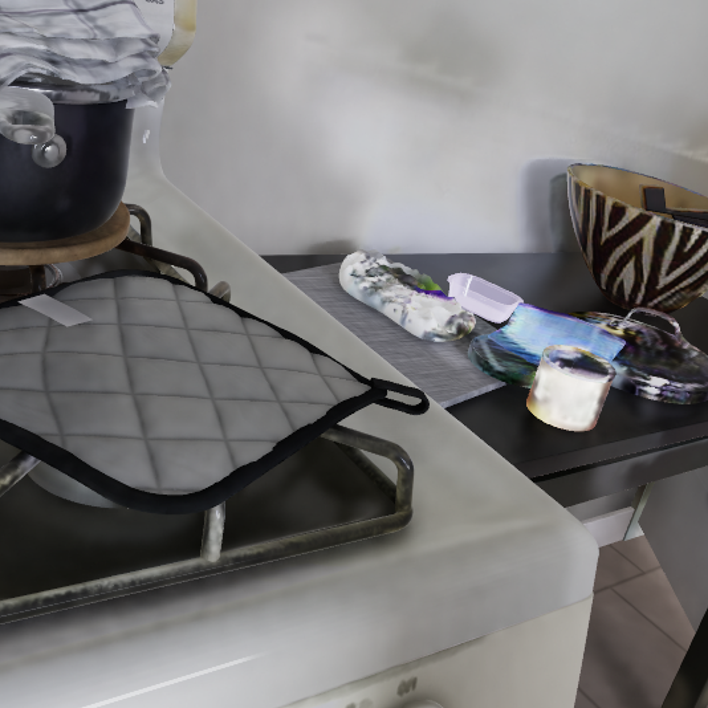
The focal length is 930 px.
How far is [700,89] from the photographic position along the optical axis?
159.6 centimetres

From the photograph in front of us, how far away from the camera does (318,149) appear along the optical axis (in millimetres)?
1202

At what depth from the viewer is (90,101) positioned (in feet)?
1.60

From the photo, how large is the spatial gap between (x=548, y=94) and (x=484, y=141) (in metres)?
0.13

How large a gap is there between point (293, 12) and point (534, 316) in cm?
46.5

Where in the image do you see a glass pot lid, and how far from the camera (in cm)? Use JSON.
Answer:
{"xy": [667, 374], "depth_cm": 109.6}

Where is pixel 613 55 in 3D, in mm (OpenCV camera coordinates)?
(407, -470, 1430)

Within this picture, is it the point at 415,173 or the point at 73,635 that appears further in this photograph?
the point at 415,173

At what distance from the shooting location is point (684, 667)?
5.088 feet

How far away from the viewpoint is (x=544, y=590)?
42.8 cm

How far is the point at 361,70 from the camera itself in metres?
1.18

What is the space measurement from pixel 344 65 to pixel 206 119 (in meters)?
0.20

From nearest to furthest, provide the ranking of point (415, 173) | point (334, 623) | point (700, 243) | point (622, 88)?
point (334, 623)
point (700, 243)
point (415, 173)
point (622, 88)

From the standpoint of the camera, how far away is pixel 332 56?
1.15 meters

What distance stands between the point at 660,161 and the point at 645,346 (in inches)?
24.09

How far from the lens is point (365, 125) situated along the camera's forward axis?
1226mm

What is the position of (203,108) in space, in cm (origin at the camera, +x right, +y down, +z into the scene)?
(-17.5, -28.7, 108.5)

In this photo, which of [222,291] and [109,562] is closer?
[109,562]
